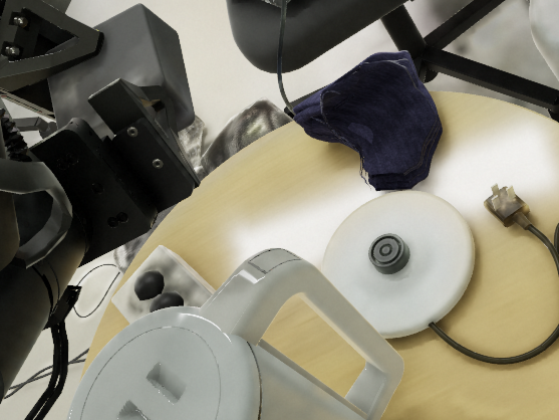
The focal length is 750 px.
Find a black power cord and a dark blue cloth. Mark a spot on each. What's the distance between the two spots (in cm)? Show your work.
Black power cord: pixel (512, 210), depth ≈ 64.5 cm
Dark blue cloth: pixel (392, 132), depth ≈ 74.5 cm
Difference across the image ≈ 11.5 cm
Depth difference = 74.5 - 64.5 = 10.0 cm
Straight-line distance = sqrt(difference across the image^2 + depth difference^2) = sqrt(11.5^2 + 10.0^2) = 15.2 cm
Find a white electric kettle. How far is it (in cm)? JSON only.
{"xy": [125, 416], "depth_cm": 44.0}
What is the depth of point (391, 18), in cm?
150.6
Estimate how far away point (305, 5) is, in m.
1.269
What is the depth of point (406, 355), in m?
0.637
